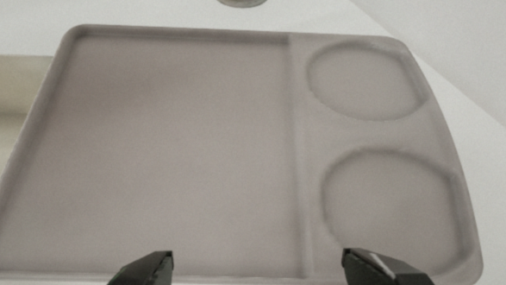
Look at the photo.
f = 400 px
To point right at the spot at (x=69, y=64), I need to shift 11.6 cm left and 2.5 cm up.
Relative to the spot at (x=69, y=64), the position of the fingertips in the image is lower.
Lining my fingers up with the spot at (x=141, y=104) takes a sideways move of 6.3 cm left.
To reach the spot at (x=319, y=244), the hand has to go right.
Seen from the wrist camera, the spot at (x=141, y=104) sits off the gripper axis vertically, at 0.6 cm up.
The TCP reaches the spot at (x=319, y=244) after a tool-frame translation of 3.4 cm right, 4.2 cm down and 7.1 cm forward.
